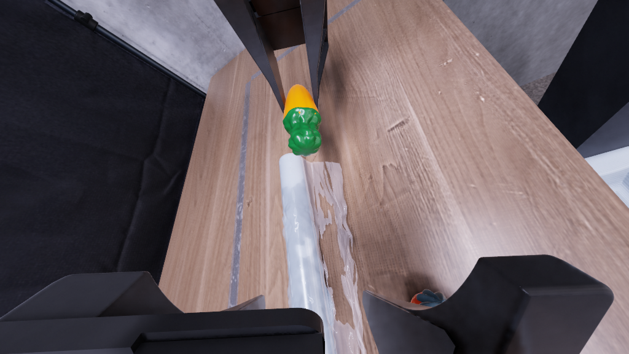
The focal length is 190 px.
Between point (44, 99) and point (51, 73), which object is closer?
point (44, 99)

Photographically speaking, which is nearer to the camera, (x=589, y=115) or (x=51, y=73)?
(x=589, y=115)

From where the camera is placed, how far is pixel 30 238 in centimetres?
34.6

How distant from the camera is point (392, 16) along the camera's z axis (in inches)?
15.12

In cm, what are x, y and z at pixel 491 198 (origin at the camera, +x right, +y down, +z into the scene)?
(18.5, 2.3, 20.4)

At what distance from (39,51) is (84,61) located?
0.074 meters

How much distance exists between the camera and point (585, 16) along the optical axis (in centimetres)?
76.3

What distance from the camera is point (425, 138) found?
10.32 inches

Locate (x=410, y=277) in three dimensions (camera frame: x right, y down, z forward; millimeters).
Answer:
(106, 111, 215)

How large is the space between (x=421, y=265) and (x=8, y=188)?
676 millimetres

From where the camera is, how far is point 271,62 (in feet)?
0.616

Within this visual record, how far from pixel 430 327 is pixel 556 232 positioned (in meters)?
0.205

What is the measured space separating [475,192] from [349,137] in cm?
18.4

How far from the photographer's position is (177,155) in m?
0.622

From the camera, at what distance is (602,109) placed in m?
0.375

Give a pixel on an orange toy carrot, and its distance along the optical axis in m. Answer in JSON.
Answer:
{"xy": [296, 110], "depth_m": 0.190}

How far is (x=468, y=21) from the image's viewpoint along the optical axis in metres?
0.738

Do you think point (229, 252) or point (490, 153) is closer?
point (490, 153)
